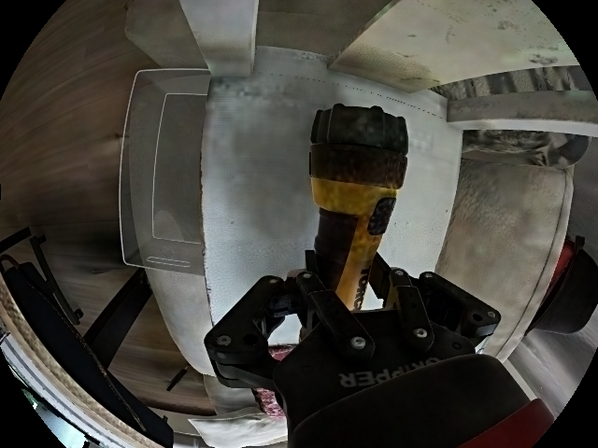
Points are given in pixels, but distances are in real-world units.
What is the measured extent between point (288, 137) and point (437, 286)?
0.482 ft

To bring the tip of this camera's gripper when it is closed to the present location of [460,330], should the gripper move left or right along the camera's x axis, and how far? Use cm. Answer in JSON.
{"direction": "right", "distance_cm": 4.7}

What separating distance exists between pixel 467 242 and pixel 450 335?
31.2cm

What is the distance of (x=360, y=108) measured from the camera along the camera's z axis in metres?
0.10

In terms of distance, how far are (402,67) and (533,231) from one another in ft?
0.95

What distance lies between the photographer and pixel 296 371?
6.2cm

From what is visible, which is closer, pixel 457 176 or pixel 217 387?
pixel 457 176

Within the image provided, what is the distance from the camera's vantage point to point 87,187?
0.70 meters

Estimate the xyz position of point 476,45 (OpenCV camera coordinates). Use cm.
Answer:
(9.3, -9.4, 6.2)

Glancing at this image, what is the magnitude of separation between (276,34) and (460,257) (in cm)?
46.4

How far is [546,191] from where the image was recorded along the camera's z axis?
6.41 inches

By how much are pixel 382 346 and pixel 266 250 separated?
0.446 feet

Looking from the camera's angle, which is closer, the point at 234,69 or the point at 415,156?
the point at 234,69

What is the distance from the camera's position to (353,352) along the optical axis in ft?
0.21

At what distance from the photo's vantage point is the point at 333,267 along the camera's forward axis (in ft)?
0.45

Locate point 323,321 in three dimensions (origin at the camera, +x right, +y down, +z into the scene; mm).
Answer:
(10, 39, 83)

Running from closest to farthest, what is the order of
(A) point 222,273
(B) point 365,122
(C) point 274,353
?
(B) point 365,122 < (A) point 222,273 < (C) point 274,353

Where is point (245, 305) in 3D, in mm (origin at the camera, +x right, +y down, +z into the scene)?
(-24, 36, 93)

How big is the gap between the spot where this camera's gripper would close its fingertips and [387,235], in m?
0.07

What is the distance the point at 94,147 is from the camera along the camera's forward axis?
65.7 cm

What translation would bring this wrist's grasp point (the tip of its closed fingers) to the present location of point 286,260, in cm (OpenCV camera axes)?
(-4.3, 0.5, 2.9)

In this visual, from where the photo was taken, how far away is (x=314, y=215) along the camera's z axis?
190mm

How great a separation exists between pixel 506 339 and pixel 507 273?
14.9 centimetres

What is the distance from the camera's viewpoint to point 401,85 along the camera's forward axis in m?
0.15

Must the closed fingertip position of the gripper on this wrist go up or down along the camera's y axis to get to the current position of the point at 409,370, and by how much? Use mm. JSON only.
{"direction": "down", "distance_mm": 22}

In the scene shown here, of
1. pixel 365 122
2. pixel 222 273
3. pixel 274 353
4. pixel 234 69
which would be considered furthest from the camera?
pixel 274 353

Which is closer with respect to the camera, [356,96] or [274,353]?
[356,96]
